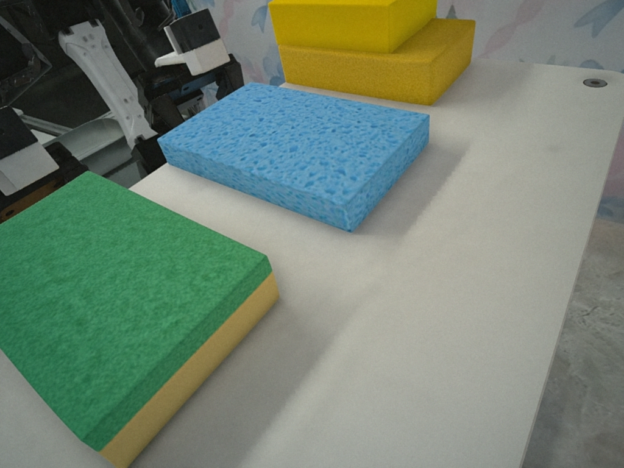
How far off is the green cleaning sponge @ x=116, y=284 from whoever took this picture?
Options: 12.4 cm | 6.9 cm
12.4 cm

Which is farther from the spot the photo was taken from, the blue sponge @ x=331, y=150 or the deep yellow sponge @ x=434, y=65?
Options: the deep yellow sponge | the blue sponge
the deep yellow sponge

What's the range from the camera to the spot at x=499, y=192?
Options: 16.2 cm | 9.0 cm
16.2 cm

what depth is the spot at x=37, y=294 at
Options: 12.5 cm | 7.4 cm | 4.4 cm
12.5 cm

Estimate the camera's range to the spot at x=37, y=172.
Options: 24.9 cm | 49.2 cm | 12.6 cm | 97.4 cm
24.9 cm

